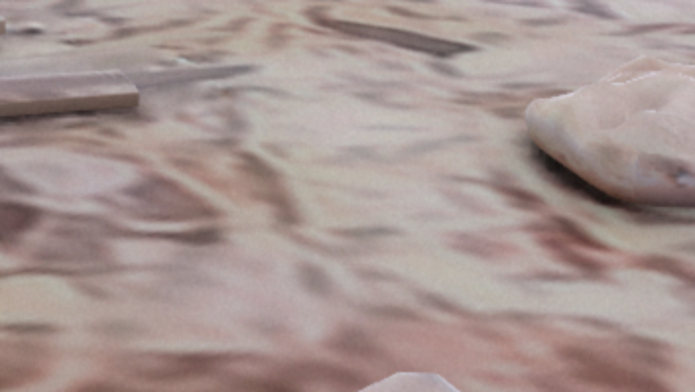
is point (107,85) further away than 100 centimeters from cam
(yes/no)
No

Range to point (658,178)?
35.7 centimeters

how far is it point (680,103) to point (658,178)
3.1 centimeters

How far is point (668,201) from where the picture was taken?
36.3 centimeters

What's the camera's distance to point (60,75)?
40.8 centimeters

